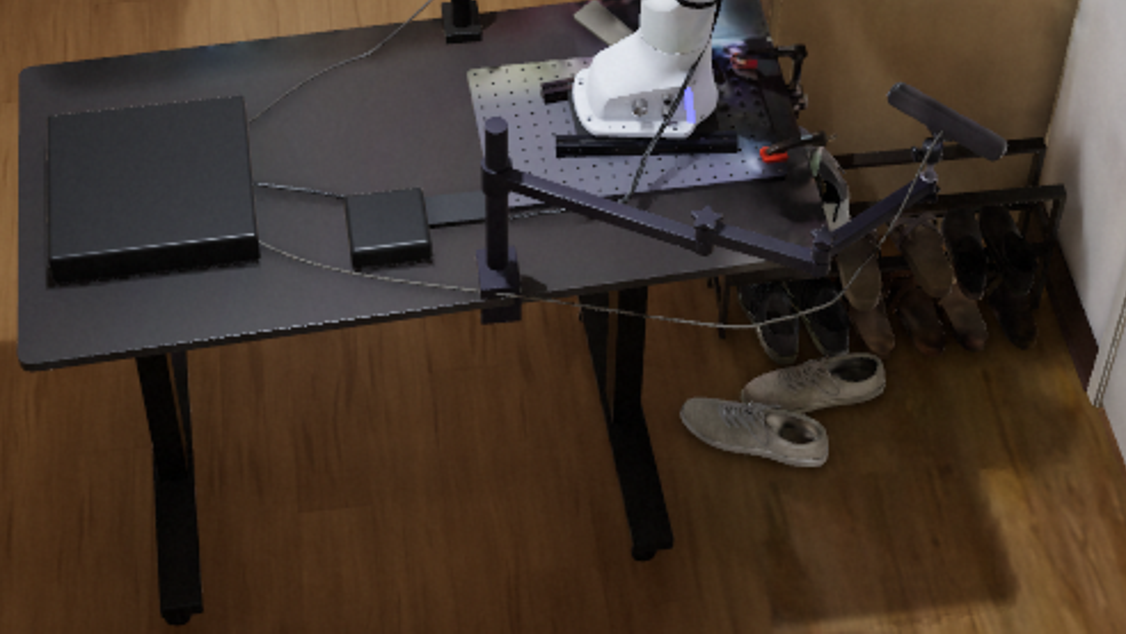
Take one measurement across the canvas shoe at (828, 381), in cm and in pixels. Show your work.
Actual size ≈ 26.5 cm
Endpoints: (741, 398), (883, 371)
Size in the image = √((883 - 741)² + (398 - 371)²) = 145 px
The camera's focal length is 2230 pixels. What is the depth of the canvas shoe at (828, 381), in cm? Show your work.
Distance = focal length × actual size / size in the image = 2230 × 26.5 / 145 = 407.6 cm
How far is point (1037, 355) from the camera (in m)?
4.230
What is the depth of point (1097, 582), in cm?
387.9
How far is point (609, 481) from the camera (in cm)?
400.2
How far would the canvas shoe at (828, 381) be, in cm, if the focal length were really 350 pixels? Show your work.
Distance = focal length × actual size / size in the image = 350 × 26.5 / 145 = 64.0 cm
